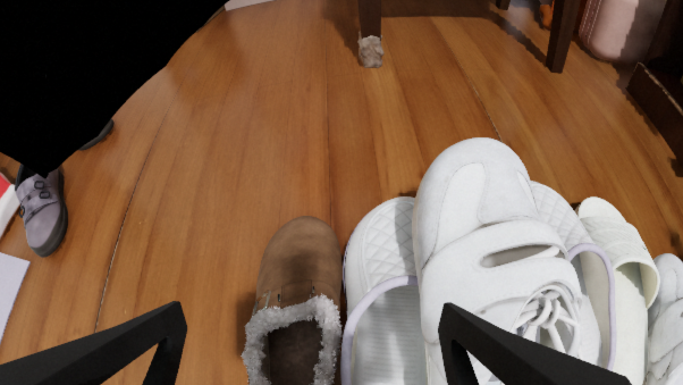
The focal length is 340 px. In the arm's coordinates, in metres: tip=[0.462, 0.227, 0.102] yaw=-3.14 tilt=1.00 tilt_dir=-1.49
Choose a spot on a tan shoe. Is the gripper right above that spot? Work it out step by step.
Tan shoe: at (304, 377)
Where the gripper would land: (344, 375)
Offset right in the picture ≈ -0.042 m
Offset up in the picture ≈ 0.005 m
Picture right, in the arm's axes = (cos(yaw), sin(yaw)) = (cos(-3.14), sin(-3.14)) = (-1.000, -0.002)
Picture up, in the arm's axes = (-sin(yaw), cos(yaw)) = (0.002, -1.000)
Move = offset right · picture right + offset up · picture up = -0.042 · (-1.000, -0.002) + 0.005 · (0.002, -1.000) = (0.042, -0.005) m
Target = tip + move = (0.462, 0.227) + (0.042, -0.005) = (0.504, 0.222) m
Length of the move = √(0.042² + (-0.005)²) = 0.042 m
Lined up (within 0.02 m)? 0.042 ≥ 0.02, so no
